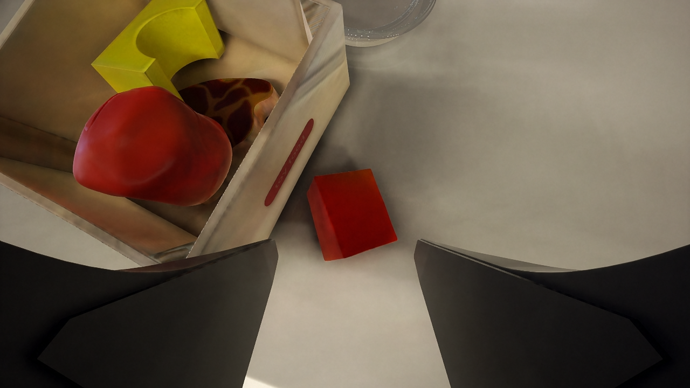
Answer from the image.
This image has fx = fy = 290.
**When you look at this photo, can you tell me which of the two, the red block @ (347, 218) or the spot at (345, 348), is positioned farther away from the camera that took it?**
the spot at (345, 348)

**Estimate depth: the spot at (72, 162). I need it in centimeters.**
approximately 17.2cm

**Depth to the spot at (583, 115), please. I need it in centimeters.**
approximately 17.2cm

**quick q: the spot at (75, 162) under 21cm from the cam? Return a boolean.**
true

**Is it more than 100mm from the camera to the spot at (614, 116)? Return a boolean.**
true

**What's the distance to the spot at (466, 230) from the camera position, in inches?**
approximately 6.5in

